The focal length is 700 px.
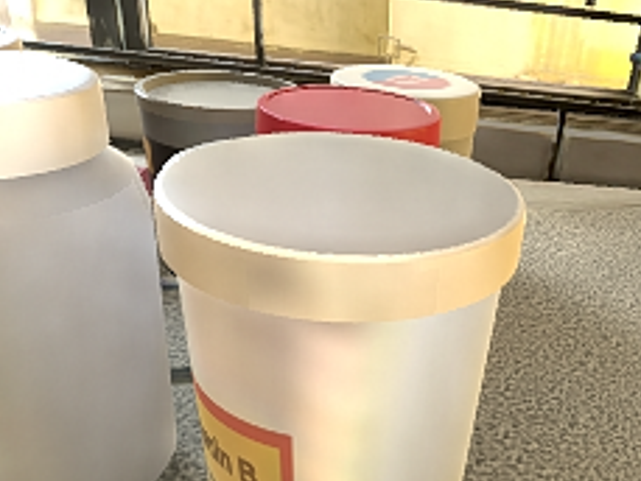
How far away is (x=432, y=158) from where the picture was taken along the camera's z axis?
20.3cm

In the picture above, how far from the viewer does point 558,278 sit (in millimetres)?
428

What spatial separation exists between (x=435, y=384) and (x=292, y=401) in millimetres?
34

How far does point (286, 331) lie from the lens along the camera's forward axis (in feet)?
0.504

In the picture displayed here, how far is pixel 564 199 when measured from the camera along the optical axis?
1.836 feet

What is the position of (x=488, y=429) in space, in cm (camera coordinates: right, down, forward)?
(7.4, 8.2, 29.1)

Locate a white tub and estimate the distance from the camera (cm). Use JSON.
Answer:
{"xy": [292, 364], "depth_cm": 15.7}

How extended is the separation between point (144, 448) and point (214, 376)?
88 mm

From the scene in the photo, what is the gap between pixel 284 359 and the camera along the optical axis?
0.515ft

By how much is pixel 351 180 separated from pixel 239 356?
53mm

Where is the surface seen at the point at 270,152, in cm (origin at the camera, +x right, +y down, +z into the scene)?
(-1.2, -2.3, 20.1)

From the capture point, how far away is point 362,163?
0.642 feet

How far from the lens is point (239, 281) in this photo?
14.9 centimetres

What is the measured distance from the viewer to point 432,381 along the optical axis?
0.534ft

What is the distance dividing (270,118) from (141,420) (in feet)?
0.476
